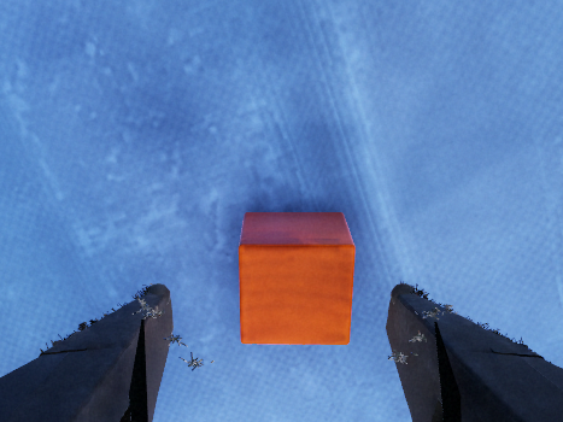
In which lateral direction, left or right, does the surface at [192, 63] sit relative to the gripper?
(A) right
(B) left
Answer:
B
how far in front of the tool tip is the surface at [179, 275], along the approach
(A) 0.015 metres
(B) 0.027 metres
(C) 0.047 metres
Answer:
B
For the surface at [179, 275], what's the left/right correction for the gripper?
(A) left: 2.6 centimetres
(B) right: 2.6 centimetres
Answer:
A
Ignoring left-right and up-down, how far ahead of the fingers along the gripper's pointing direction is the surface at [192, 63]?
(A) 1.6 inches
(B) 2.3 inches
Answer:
A
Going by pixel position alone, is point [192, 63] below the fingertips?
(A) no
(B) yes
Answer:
A
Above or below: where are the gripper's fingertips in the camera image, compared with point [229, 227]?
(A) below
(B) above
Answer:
A
